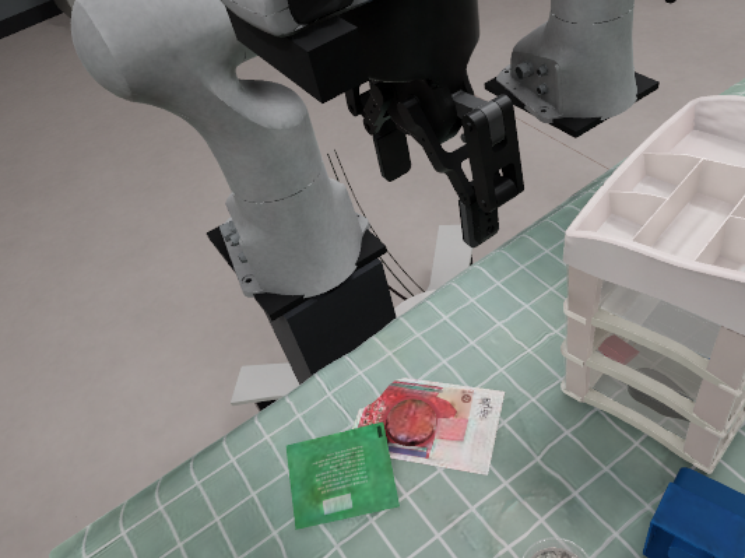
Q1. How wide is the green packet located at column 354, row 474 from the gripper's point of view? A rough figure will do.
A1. Somewhere near 4 inches.

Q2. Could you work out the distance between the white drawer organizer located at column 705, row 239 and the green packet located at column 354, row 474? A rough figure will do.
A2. I'd say 15 inches.

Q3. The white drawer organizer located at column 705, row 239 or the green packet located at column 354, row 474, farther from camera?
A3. The green packet sits farther back.

